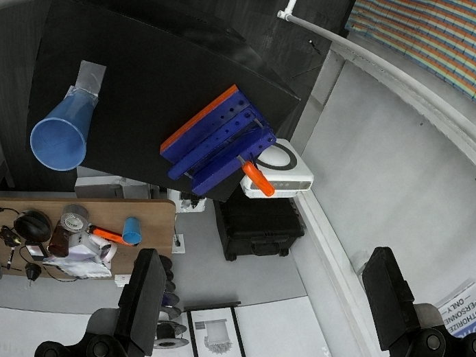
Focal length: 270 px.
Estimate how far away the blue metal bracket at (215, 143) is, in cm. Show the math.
True size ≈ 19.5 cm
Edge pixels: (172, 179), (257, 110)
Apparent size = √((257 - 172)² + (179 - 110)²) = 109 px
Distance = focal length × true size / apparent size = 270 × 19.5 / 109 = 48.3 cm
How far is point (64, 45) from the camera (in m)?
0.30
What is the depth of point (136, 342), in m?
0.07
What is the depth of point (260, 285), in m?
1.56
